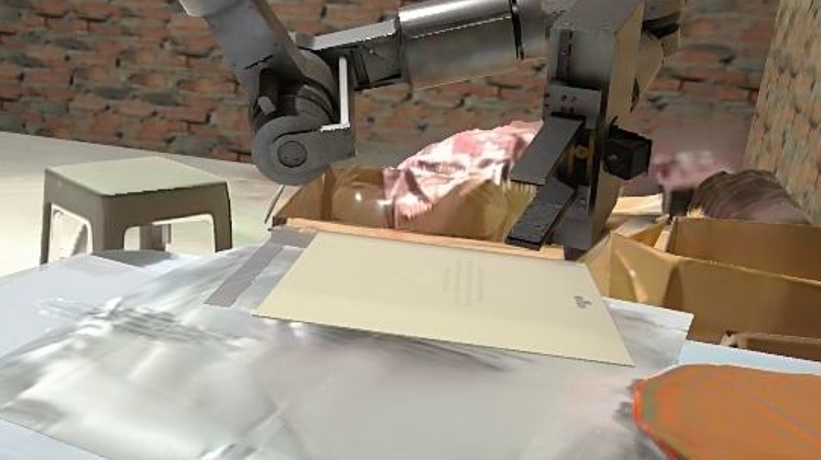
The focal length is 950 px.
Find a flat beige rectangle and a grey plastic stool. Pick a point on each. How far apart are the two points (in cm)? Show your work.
Flat beige rectangle: pixel (379, 289), depth ≈ 46.9 cm
Grey plastic stool: pixel (147, 189), depth ≈ 177.4 cm
Offset in the image plane ≈ 46.5 cm
Depth offset = 177.4 − 46.9 = 130.5 cm
Straight-line distance = √(offset in the image plane² + depth offset²) = √(46.5² + 130.5²) = 138.5 cm
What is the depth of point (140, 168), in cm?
192.0
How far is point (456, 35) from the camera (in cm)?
80.2
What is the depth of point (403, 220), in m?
2.084
